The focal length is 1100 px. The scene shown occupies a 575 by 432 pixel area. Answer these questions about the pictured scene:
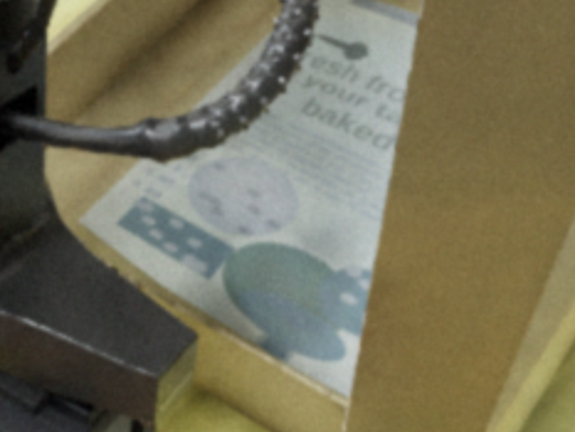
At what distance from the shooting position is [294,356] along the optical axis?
38.8 cm

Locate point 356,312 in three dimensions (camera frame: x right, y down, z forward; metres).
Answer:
(0.024, 0.034, 0.399)

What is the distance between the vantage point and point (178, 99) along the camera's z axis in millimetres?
472

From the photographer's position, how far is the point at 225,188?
1.432 ft

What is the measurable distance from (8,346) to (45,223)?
0.090ft

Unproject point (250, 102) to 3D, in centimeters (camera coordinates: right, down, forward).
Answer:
(-0.6, -2.0, 19.0)

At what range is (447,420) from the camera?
29.3cm

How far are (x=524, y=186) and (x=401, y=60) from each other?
0.898ft

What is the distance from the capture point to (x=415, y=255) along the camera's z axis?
234mm

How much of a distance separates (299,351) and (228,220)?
0.212ft

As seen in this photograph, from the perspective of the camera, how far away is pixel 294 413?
1.152 feet

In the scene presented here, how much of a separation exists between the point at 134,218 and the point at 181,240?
2.2 centimetres

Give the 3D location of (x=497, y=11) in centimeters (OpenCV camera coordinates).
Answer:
(3.3, -3.3, 17.9)

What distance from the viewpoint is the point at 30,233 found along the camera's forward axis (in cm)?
21.6

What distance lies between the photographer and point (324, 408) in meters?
0.34

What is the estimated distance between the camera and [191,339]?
0.21 m
